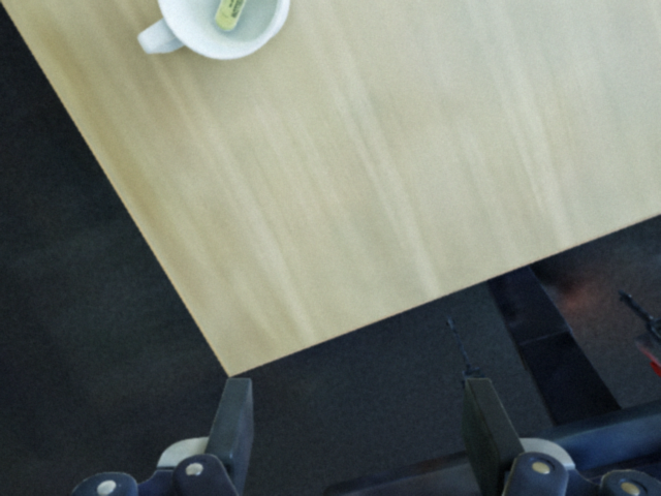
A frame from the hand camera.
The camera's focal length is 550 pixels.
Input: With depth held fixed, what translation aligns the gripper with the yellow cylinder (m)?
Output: 0.092 to the left, 0.137 up
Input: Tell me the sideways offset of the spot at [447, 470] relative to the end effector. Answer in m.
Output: 0.107 to the right
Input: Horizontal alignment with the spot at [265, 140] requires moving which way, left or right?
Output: left
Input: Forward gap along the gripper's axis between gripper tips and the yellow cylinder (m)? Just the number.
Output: 0.337
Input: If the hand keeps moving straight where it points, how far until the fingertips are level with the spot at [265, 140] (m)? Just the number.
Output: 0.373
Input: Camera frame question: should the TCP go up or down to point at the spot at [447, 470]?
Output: down
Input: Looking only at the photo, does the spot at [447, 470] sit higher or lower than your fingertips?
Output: lower
